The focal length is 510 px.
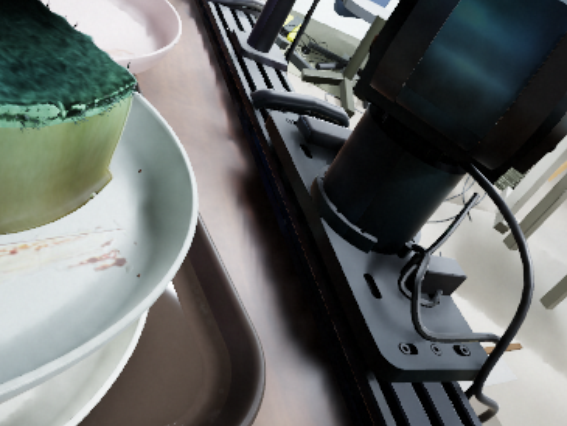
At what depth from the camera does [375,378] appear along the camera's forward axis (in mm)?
229

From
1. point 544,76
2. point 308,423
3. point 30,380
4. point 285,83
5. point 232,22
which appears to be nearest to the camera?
point 30,380

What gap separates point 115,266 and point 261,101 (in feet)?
0.787

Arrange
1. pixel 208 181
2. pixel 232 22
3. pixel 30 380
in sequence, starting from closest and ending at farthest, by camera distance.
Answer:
pixel 30 380 < pixel 208 181 < pixel 232 22

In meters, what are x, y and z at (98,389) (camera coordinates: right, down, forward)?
(-0.056, 0.054, 0.161)

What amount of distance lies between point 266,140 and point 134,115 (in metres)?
0.153

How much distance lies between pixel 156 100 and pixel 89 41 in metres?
0.270

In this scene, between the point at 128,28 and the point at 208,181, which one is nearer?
the point at 208,181

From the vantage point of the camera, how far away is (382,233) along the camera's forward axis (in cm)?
26.2

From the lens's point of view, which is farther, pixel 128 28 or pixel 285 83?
pixel 285 83

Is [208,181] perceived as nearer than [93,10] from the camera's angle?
Yes

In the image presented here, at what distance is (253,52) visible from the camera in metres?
0.456

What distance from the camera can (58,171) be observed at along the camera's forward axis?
3.69 inches

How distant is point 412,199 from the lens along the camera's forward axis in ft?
0.818

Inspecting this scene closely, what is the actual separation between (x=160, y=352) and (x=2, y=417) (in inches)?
2.35

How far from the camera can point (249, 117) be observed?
15.66 inches

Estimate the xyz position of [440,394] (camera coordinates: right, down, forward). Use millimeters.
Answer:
(75, 85, 242)

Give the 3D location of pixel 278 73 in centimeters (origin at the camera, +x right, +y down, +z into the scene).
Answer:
(-0.4, -13.3, 47.7)

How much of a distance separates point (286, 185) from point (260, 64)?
190 mm

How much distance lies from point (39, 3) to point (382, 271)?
0.656 ft

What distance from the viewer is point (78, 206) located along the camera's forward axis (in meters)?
0.100

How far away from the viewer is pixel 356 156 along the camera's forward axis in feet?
0.838

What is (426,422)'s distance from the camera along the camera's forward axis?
0.224 metres
